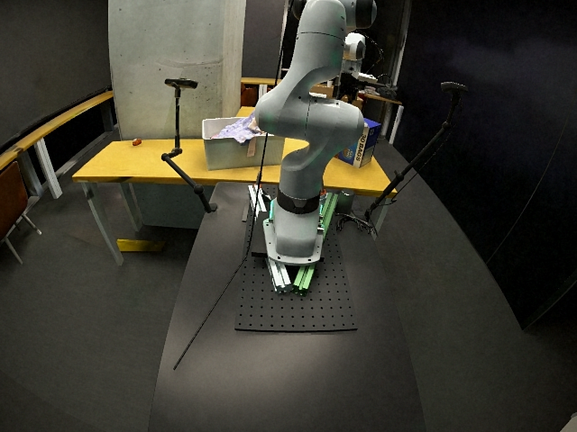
Query: Depth-wise, which is further back, the yellow strip located at (137, 245) or the metal cup located at (348, 199)?
Result: The yellow strip is the farther one.
Query: Give an estimate of the distance between pixel (499, 98) and pixel (278, 378).
Result: 265.3 centimeters
Query: Estimate how far from the lens the purple checked cloth located at (240, 130) is.
Result: Roughly 107.4 centimeters from the viewpoint.
Query: Find the distance between pixel (315, 379) and the camera.
Result: Roughly 46.4 centimeters.
